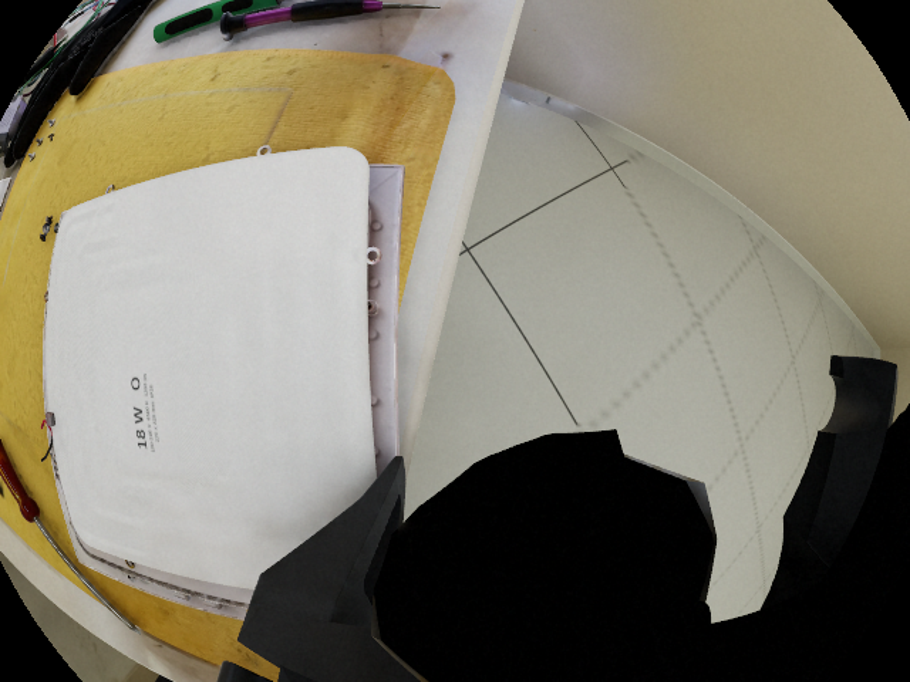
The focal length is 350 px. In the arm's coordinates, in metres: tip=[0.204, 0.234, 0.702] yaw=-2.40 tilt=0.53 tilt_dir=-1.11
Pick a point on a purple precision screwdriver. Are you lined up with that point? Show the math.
Purple precision screwdriver: pixel (329, 9)
Where the gripper would land: (409, 373)
Gap right in the image ~ -0.078 m
Gap up in the image ~ 0.239 m
Image right, in the arm's axes = (cos(yaw), sin(yaw)) = (cos(-2.40), sin(-2.40)) = (-0.737, -0.675)
Image up, in the arm's axes = (-sin(yaw), cos(yaw)) = (0.675, -0.737)
Move = gap right * image right + gap up * image up = -0.078 * (-0.737, -0.675) + 0.239 * (0.675, -0.737) = (0.219, -0.123) m
New position = tip + move = (0.204, 0.234) + (0.219, -0.123) = (0.423, 0.111) m
Distance to move = sqrt(0.219**2 + (-0.123)**2) = 0.251 m
Lined up (within 0.02 m)? 0.251 >= 0.02, so no
